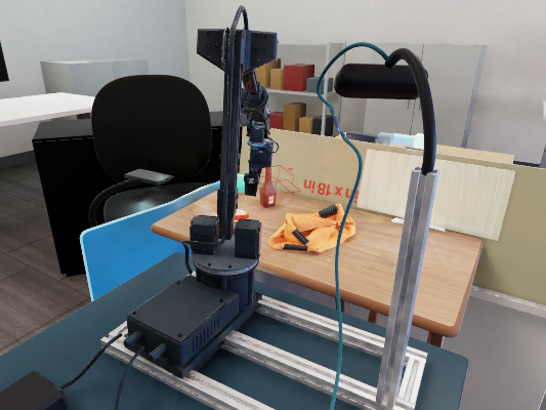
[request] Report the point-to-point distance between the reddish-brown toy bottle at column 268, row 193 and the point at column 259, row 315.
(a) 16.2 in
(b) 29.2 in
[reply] a
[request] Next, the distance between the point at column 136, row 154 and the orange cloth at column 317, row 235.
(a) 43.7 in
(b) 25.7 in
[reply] a
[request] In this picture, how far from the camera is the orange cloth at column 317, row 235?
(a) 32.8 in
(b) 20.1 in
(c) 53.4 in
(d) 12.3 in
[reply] a
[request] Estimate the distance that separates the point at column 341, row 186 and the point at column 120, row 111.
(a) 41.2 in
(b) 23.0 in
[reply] a
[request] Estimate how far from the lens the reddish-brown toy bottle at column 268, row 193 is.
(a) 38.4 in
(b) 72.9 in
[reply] a
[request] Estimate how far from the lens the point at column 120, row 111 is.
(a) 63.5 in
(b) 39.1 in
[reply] a
